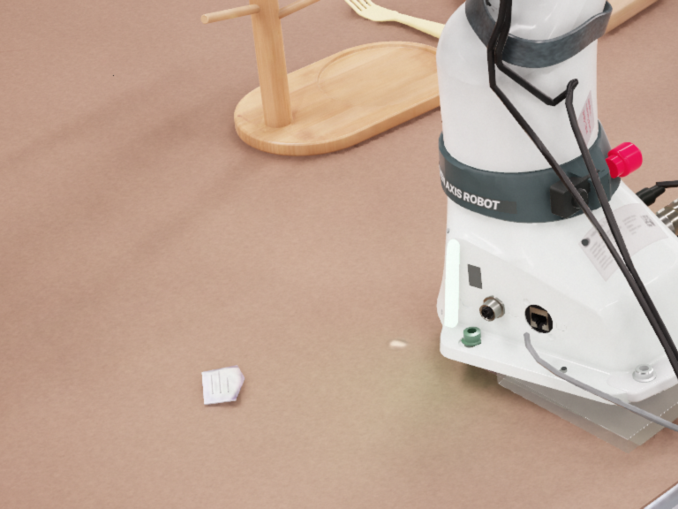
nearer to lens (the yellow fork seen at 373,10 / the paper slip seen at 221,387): the paper slip
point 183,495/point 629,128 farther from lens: point 629,128
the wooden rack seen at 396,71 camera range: 2.11 m
